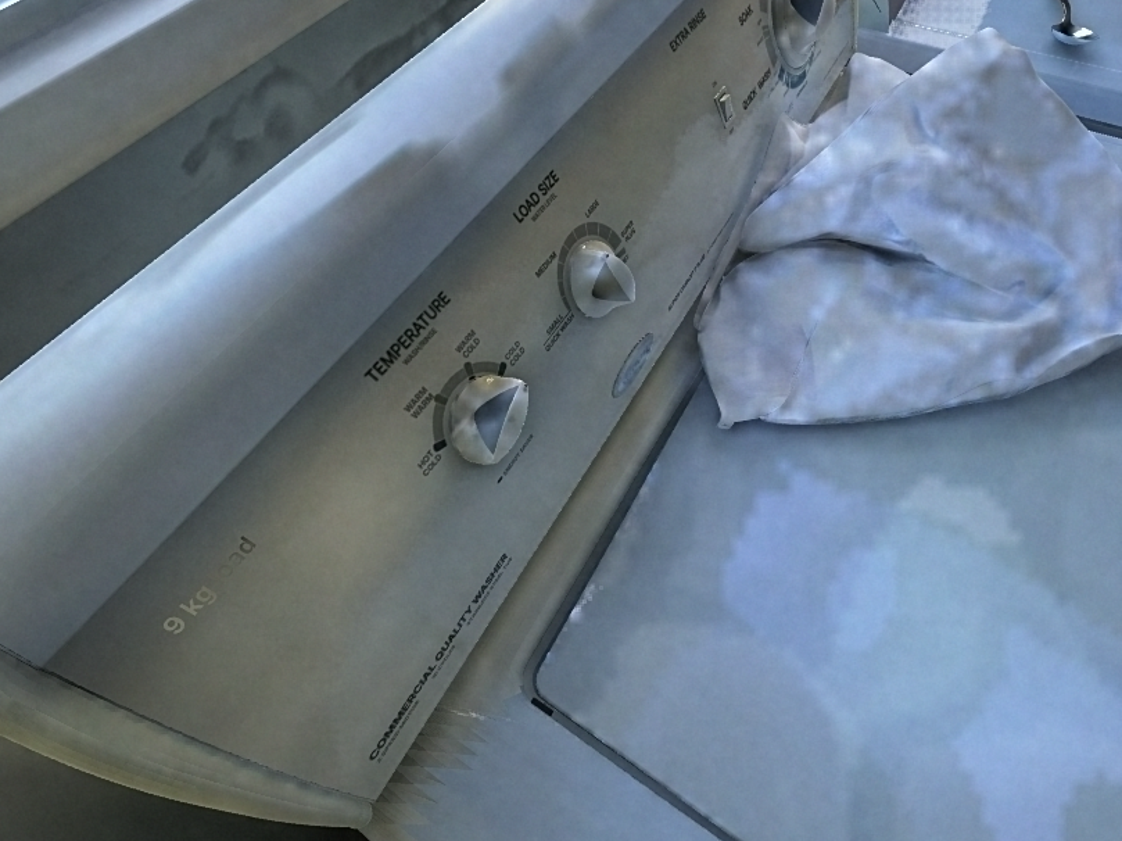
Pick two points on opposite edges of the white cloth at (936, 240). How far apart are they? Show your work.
True size: about 21.7 cm
Edges: (904, 72), (968, 403)
Size in the image = sqrt((968 - 904)^2 + (403 - 72)^2) = 337 px
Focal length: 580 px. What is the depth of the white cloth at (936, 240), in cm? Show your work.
Depth = focal length * true size / size in the image = 580 * 21.7 / 337 = 37.3 cm
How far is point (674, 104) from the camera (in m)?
0.34
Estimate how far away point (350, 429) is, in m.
0.22
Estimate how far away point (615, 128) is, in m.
0.31
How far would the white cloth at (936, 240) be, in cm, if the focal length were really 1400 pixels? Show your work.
Depth = focal length * true size / size in the image = 1400 * 21.7 / 337 = 90.1 cm
